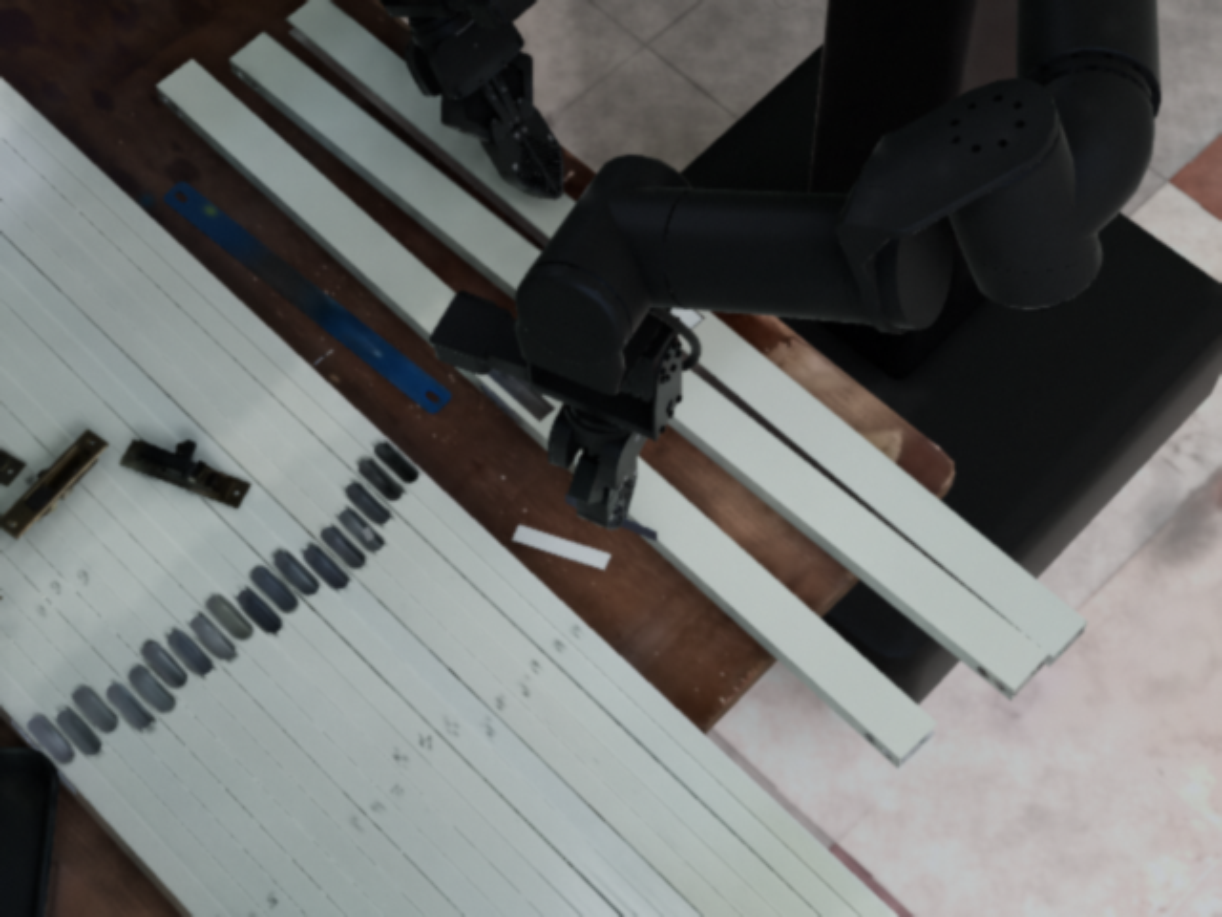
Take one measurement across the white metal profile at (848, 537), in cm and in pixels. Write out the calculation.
Real size ≈ 4.4 cm
Endpoints: (832, 557), (869, 512)
Size in pixels = sqrt((869 - 832)^2 + (557 - 512)^2) = 58 px
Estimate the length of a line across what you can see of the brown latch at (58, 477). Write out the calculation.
Real size ≈ 10.1 cm
Endpoints: (8, 534), (97, 435)
Size in pixels = sqrt((97 - 8)^2 + (534 - 435)^2) = 133 px
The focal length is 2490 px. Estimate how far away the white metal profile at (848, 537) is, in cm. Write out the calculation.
Depth = focal length * real size / size in pixels = 2490 * 4.4 / 58 = 188.9 cm
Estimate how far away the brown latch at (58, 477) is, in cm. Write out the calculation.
Depth = focal length * real size / size in pixels = 2490 * 10.1 / 133 = 189.1 cm
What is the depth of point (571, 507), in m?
1.914
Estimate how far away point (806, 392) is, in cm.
193.7
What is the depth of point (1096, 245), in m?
1.447
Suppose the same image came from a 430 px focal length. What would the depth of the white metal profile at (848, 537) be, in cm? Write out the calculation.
Depth = focal length * real size / size in pixels = 430 * 4.4 / 58 = 32.6 cm
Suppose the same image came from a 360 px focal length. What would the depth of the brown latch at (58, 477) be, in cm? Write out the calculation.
Depth = focal length * real size / size in pixels = 360 * 10.1 / 133 = 27.3 cm
